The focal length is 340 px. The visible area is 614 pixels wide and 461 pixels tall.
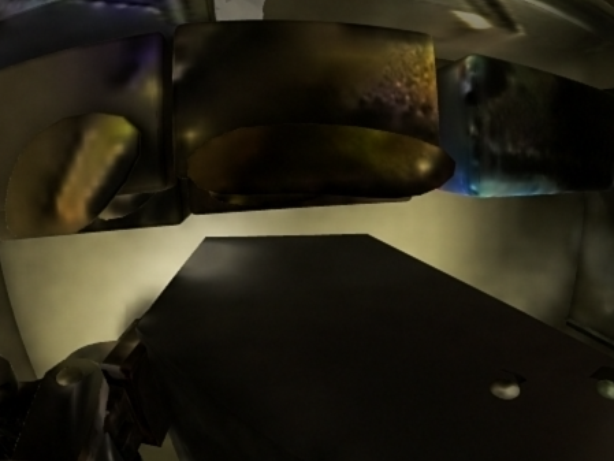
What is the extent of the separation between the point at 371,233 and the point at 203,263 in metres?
0.197

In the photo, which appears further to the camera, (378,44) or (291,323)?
(378,44)

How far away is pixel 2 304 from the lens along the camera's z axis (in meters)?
0.211

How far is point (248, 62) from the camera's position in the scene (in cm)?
12.6

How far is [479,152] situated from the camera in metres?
0.162

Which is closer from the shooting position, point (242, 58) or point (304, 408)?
point (304, 408)

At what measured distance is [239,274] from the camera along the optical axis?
8.7 cm

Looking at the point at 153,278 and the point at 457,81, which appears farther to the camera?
the point at 153,278

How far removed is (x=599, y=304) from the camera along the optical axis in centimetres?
29.9

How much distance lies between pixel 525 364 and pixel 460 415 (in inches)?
0.70

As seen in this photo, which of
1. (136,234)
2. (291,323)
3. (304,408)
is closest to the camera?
(304,408)

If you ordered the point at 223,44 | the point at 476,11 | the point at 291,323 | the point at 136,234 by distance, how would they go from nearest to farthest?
1. the point at 291,323
2. the point at 223,44
3. the point at 476,11
4. the point at 136,234

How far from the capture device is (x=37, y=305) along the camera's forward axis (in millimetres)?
231

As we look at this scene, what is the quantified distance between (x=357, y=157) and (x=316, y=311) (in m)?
0.082

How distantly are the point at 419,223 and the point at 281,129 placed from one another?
190 millimetres

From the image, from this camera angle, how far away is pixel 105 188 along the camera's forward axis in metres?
0.117

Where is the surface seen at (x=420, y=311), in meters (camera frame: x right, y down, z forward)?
(0.023, 0.017, 0.065)

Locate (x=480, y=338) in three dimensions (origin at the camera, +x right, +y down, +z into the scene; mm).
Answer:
(32, 20, 54)

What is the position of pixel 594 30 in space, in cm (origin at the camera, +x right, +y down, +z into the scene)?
(18.6, -12.9, 13.2)

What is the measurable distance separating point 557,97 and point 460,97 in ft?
0.249

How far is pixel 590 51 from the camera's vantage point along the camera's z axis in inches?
6.65

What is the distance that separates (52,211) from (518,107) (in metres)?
0.243

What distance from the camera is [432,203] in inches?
10.95
